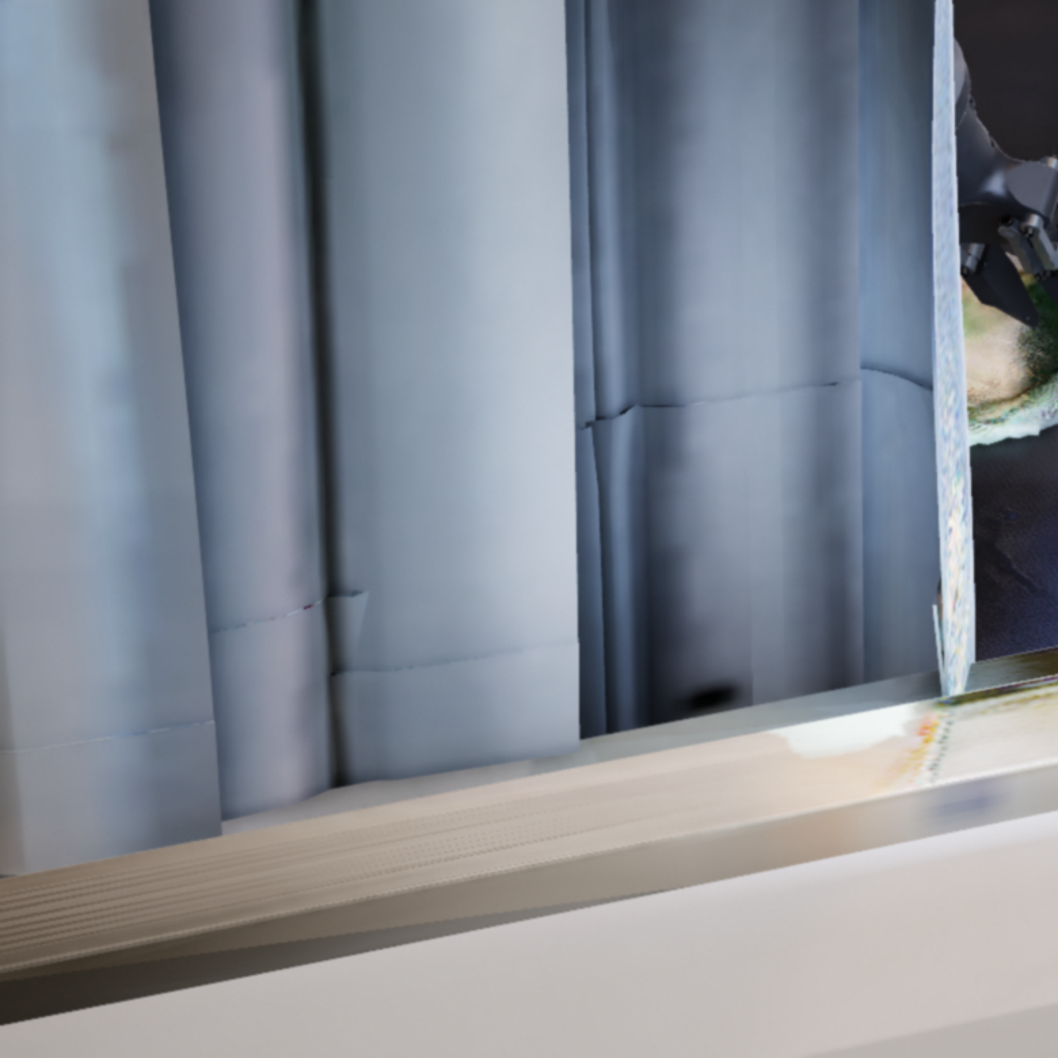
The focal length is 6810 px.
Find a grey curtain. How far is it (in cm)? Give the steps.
Pixel: (475, 529)
Endpoints: (317, 272), (570, 265)
Span in the image = √((570 − 317)² + (272 − 265)²) = 253 px
Real span ≈ 9.9 cm
Distance = focal length × real span / span in the image = 6810 × 9.9 / 253 = 266.5 cm
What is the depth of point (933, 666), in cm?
291.6
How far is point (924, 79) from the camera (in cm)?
274.3
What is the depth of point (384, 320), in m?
2.65
